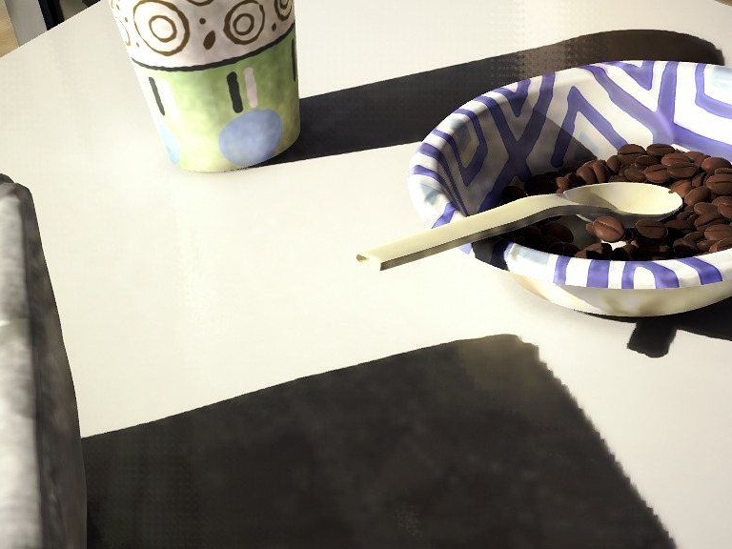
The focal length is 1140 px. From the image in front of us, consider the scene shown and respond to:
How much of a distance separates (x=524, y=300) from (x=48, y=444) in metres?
0.199

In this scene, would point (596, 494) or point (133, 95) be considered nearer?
point (596, 494)

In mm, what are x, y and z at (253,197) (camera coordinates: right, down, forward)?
(-46, -31, 463)

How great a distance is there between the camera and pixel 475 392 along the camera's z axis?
34.4 cm

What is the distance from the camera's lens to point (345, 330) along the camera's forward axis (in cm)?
37.9

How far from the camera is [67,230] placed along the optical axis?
46.0 cm

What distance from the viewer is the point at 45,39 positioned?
2.123ft

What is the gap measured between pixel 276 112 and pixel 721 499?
0.848 feet

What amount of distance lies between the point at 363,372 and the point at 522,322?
0.180 feet

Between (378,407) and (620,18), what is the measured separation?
1.001 ft

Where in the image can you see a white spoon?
(631, 200)

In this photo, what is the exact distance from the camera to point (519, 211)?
355mm

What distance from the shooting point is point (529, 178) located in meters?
0.425

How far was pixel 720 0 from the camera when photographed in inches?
20.21

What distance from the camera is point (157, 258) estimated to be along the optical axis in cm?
43.3

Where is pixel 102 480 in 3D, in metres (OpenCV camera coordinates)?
(-0.076, 0.060, 0.333)

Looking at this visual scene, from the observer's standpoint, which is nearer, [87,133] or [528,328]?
[528,328]
